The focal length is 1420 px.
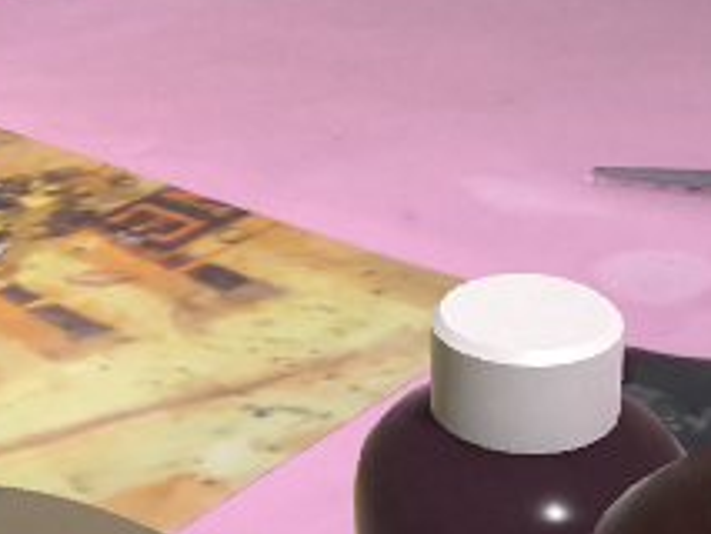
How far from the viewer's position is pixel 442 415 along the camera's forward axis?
0.147 meters

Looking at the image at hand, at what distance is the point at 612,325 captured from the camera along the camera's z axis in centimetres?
14.3

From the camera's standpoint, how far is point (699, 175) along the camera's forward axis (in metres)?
0.366

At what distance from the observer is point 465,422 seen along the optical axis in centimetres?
14.4

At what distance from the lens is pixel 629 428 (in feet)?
0.490

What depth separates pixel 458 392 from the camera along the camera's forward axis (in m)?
0.143

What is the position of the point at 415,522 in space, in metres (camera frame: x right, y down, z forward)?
(0.006, 0.025, 0.143)

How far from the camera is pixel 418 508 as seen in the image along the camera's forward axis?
14.4 cm

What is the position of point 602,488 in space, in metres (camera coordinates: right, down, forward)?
(0.024, 0.021, 0.142)

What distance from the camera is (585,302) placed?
0.148 meters

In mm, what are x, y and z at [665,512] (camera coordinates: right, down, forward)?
(21, 17, 102)

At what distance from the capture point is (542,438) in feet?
0.465
